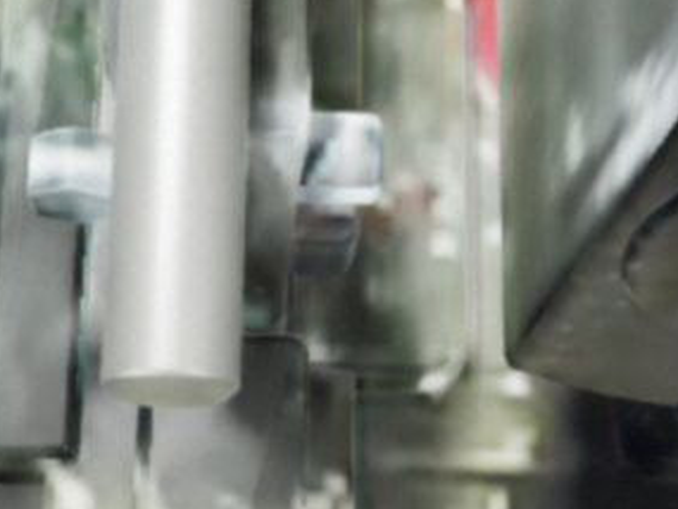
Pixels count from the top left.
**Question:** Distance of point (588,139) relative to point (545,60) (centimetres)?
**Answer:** Approx. 2.5cm

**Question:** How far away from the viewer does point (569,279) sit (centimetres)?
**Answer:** Approx. 16.7cm

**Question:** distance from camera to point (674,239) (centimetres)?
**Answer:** Approx. 15.0cm

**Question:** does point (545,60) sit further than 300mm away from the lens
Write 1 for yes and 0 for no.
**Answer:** 0

